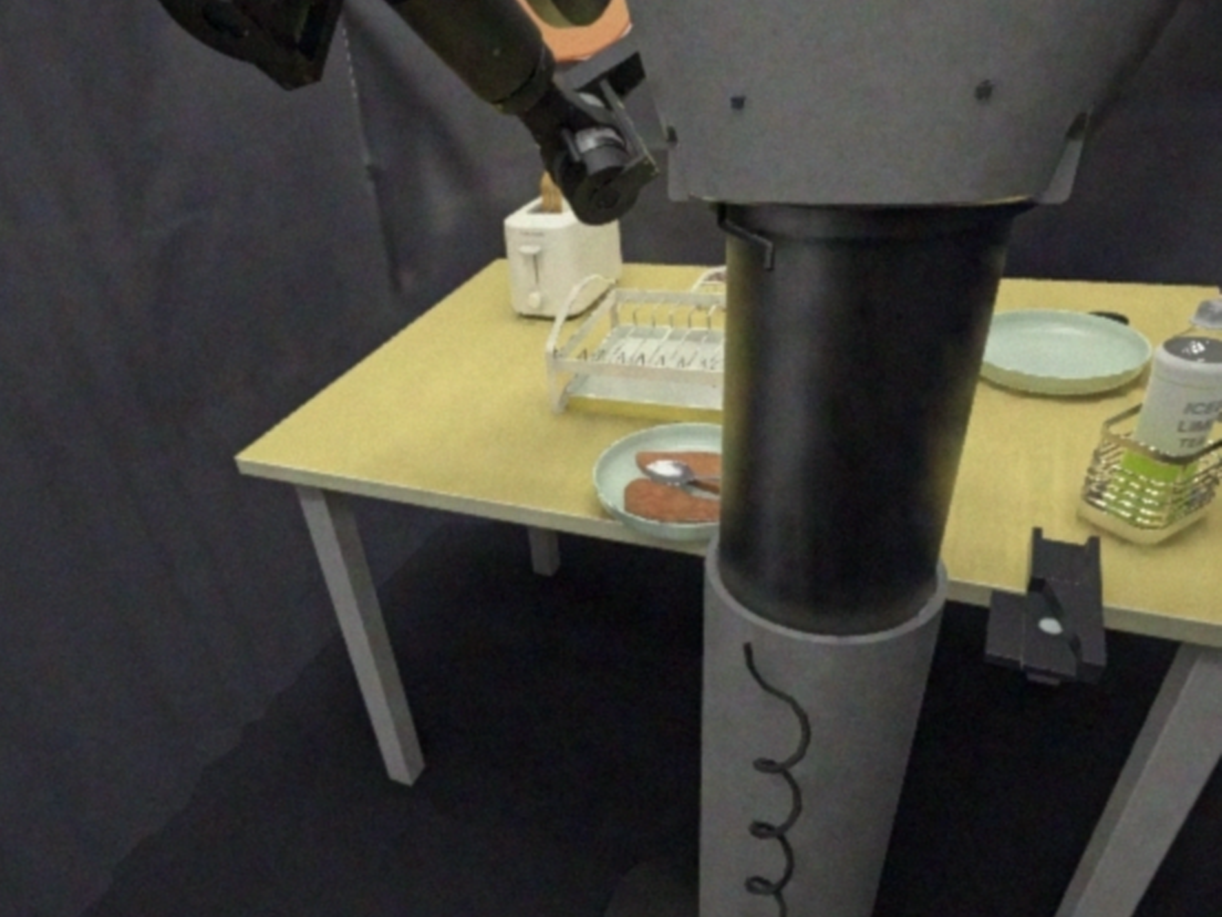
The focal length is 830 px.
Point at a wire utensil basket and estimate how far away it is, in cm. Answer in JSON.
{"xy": [1094, 510], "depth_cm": 77.2}
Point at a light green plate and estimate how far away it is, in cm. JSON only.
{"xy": [1081, 366], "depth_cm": 102.2}
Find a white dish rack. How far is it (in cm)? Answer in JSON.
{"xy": [698, 375], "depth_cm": 97.6}
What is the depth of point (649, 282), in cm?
145.3
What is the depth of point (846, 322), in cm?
45.8
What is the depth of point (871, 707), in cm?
61.5
